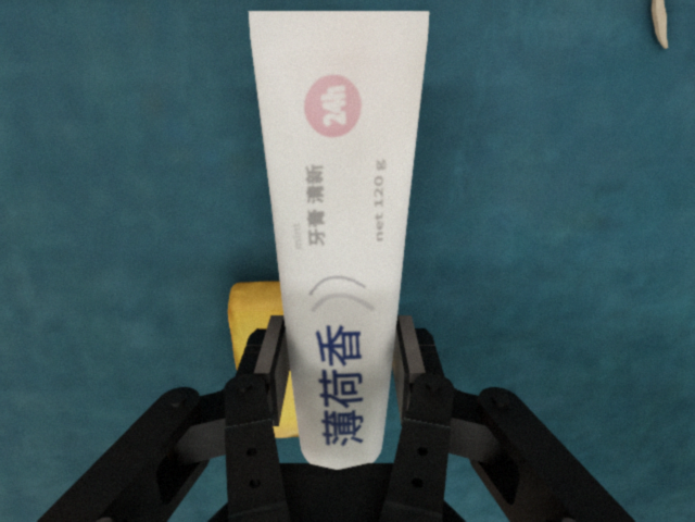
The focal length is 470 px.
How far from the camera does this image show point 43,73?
0.736ft

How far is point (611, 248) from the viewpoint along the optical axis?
0.868ft

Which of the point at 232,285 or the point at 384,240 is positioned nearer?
the point at 384,240

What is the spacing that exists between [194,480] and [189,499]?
259 millimetres

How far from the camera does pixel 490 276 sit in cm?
27.2

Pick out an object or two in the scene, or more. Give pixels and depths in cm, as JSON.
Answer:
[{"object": "rope cord", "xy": [657, 10], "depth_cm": 20.8}, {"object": "white toothpaste tube", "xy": [329, 179], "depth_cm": 14.8}]

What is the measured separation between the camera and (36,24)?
215 millimetres

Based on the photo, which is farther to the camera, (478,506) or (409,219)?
(478,506)

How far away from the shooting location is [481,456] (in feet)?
0.45

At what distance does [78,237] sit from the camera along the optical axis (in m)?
0.26

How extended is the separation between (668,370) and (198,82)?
0.33m

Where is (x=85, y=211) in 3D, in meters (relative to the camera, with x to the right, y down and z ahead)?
(-0.143, -0.027, 0.255)

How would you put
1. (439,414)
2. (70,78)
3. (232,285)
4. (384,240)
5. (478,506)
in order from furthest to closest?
(478,506)
(232,285)
(70,78)
(384,240)
(439,414)

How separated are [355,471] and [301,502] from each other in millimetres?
16

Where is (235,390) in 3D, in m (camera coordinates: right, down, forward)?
(-0.033, 0.038, 0.138)

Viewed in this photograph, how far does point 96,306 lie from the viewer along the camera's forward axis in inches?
11.07

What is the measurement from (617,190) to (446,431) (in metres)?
0.20

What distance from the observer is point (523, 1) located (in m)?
0.21
